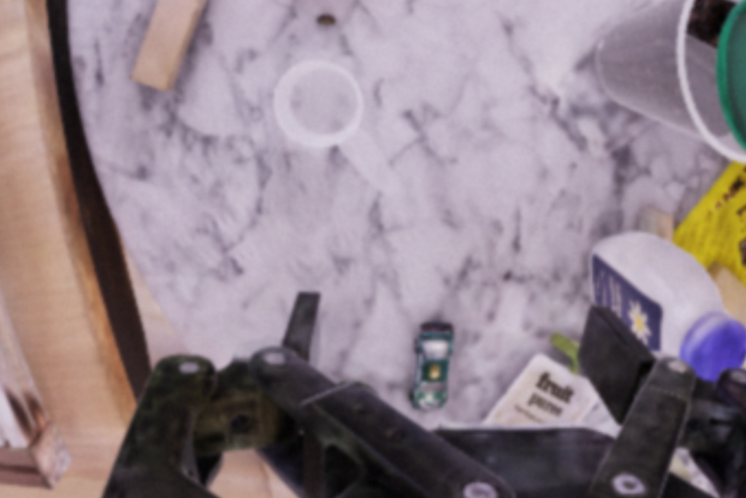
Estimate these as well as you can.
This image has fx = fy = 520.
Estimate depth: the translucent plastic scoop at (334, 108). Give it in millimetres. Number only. 305
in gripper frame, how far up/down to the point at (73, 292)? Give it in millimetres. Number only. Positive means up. -46
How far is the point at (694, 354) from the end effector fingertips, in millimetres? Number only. 147
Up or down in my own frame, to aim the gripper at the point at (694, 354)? down
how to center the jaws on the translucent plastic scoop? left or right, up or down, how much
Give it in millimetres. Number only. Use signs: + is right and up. -49, +55
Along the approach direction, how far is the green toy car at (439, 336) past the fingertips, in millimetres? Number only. 150
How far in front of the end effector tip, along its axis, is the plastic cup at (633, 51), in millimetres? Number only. 107
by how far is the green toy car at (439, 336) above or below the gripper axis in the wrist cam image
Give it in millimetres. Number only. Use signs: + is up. -93
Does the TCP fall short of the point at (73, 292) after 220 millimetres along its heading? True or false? false
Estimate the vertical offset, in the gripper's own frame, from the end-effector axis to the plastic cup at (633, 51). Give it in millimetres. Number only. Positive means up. +99
